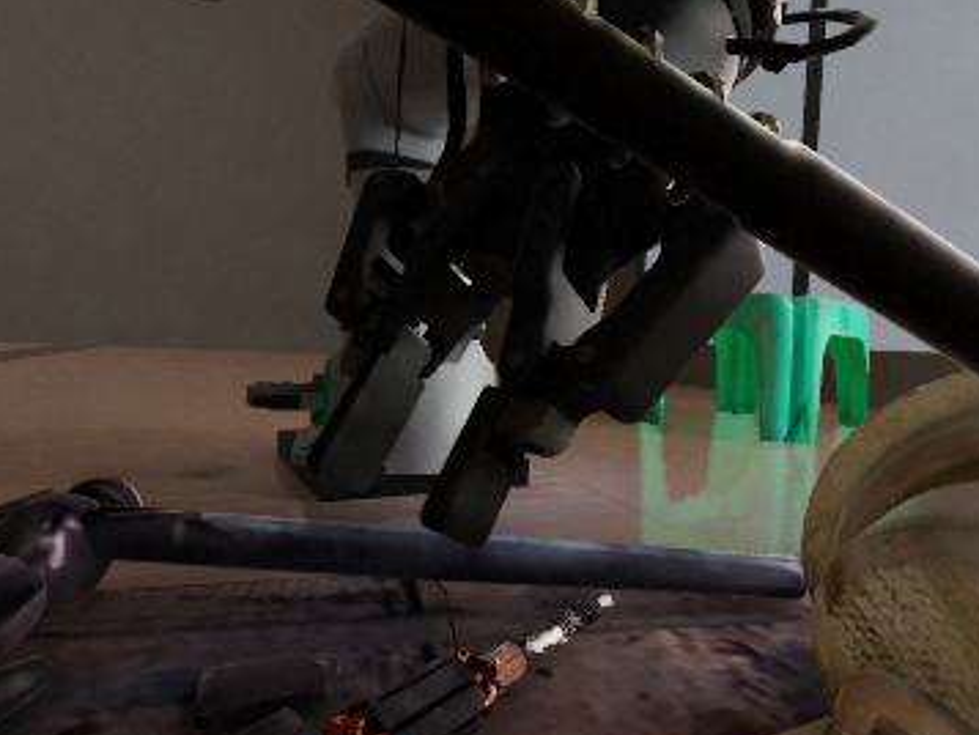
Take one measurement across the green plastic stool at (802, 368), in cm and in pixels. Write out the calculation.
Physical size ≈ 28.6 cm
Endpoints: (715, 368), (868, 368)
Size in the image = 868 − 715 = 153 px
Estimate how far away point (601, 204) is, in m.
0.174
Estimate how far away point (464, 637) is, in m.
0.244
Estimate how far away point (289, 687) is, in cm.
19.0
